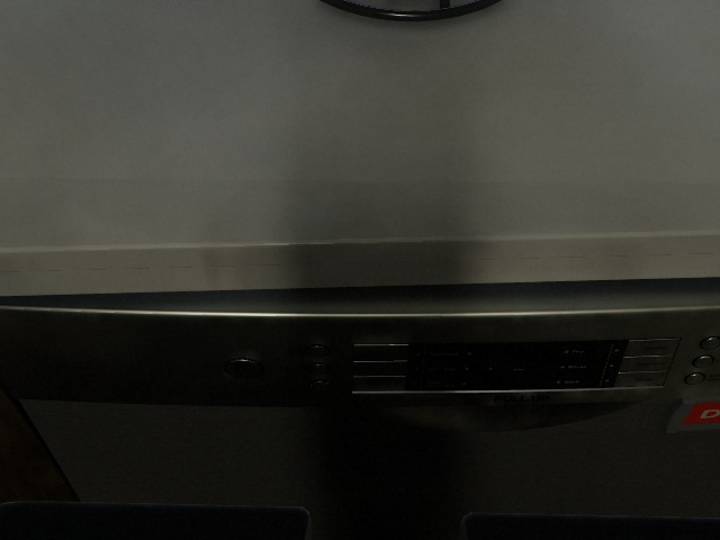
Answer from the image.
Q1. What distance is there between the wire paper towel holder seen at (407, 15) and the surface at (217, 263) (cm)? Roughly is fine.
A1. That's roughly 19 cm.

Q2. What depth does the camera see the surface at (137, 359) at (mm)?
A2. Roughly 500 mm.

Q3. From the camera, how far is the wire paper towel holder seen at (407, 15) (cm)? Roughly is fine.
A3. It's about 52 cm away.

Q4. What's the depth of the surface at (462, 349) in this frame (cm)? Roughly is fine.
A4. That's 49 cm.

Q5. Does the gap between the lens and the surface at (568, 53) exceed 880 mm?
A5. No.

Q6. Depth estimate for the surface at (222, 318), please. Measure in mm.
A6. That's 465 mm.

